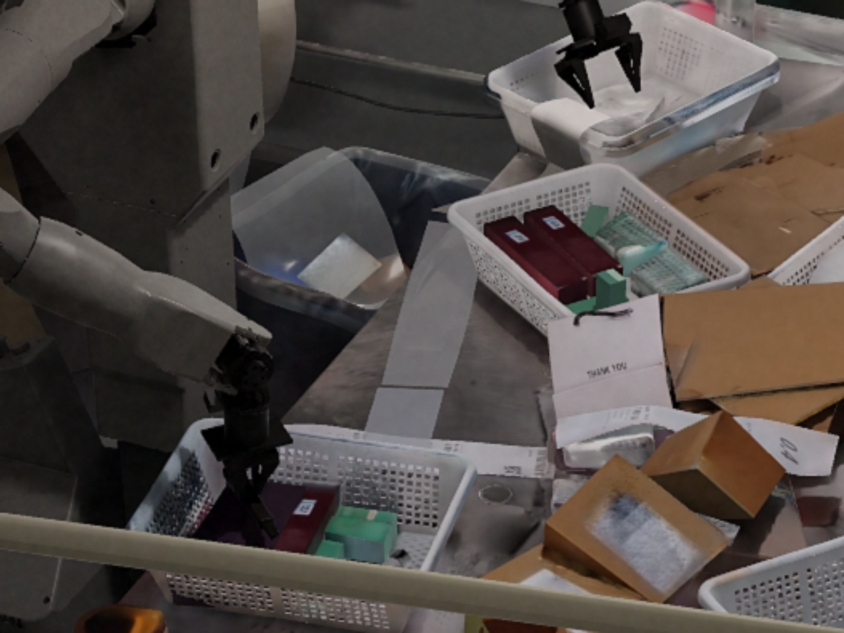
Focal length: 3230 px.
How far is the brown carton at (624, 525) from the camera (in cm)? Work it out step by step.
Actual span ~ 19.0 cm
Edges: (573, 495), (701, 570)
Apparent span = sqrt((701 - 573)**2 + (570 - 495)**2) = 148 px
Depth = focal length * actual span / apparent span = 3230 * 19.0 / 148 = 414.7 cm
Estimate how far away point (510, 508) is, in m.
4.373
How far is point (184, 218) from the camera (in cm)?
455.0
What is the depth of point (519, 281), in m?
4.676
